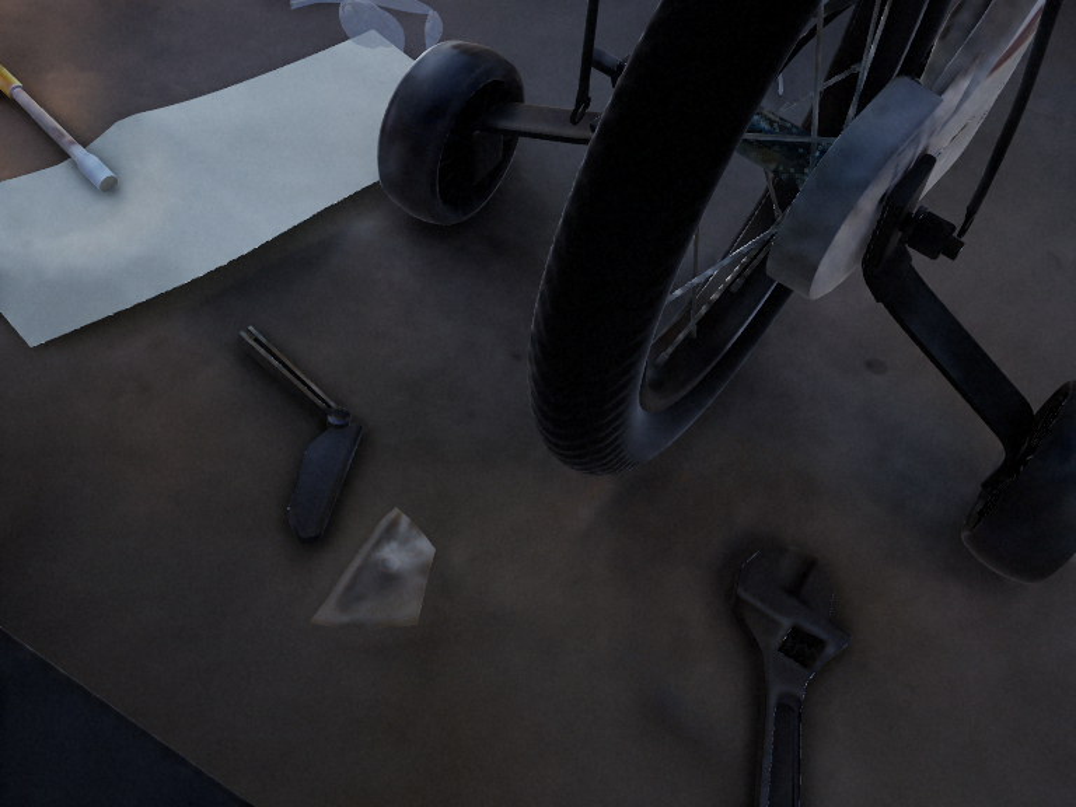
Looking at the picture, what's the actual width of the small plastic bag at (398, 576)? Give it in centimetres. Number only.
4
How far does the adjustable wrench at (799, 611) sit from the small plastic bag at (398, 576)? Give it in centimetres. Number only.
20
Checking: how far is the small plastic bag at (398, 576) from my camera right now? Give it in centimetres. Number only.
54
Where along the depth axis is the adjustable wrench at (799, 611), counting from the camera? Give it in centimetres. Number only.
56
Guess the length of the small plastic bag at (398, 576). Give it in centimetres. Number only.
6
Give the depth of the white bicycle relative to the camera. Give it in centimetres. Number only.
47
